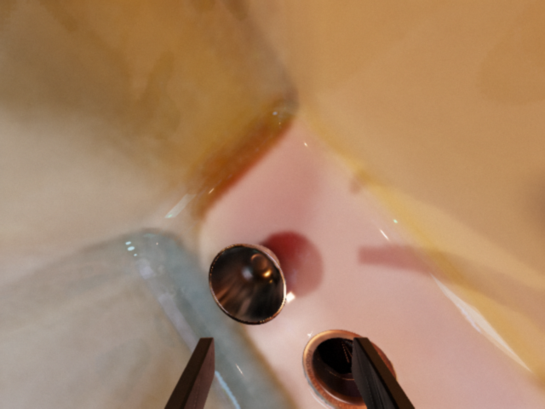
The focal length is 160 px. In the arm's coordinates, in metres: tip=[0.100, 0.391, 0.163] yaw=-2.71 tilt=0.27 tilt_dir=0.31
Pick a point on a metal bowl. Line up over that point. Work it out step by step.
Metal bowl: pixel (258, 285)
Where the gripper would land: (302, 258)
Offset right in the image: about -0.059 m
Offset up in the image: about -0.042 m
Image right, in the arm's axes = (cos(yaw), sin(yaw)) = (cos(-2.71), sin(-2.71)) = (-0.908, -0.418)
Image up, in the arm's axes = (-sin(yaw), cos(yaw)) = (0.418, -0.908)
Move = offset right * image right + offset up * image up = -0.059 * (-0.908, -0.418) + (-0.042) * (0.418, -0.908) = (0.036, 0.063) m
Goal = tip + move = (0.100, 0.391) + (0.036, 0.063) = (0.136, 0.454) m
Distance to move = sqrt(0.036^2 + 0.063^2) = 0.073 m
Lined up to begin with (within 0.02 m)? 0.073 >= 0.02, so no
